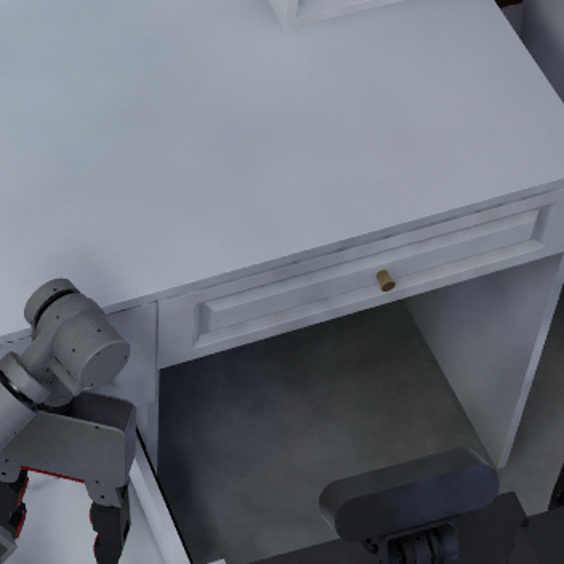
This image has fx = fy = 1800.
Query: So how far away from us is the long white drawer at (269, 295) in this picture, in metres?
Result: Approximately 2.25 m.
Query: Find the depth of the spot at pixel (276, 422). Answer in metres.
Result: Approximately 2.95 m.
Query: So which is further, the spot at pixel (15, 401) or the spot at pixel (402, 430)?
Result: The spot at pixel (402, 430).
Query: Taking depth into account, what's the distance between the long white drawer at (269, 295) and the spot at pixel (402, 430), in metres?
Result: Approximately 0.77 m.
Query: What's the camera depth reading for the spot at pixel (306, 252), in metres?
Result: Approximately 2.21 m.
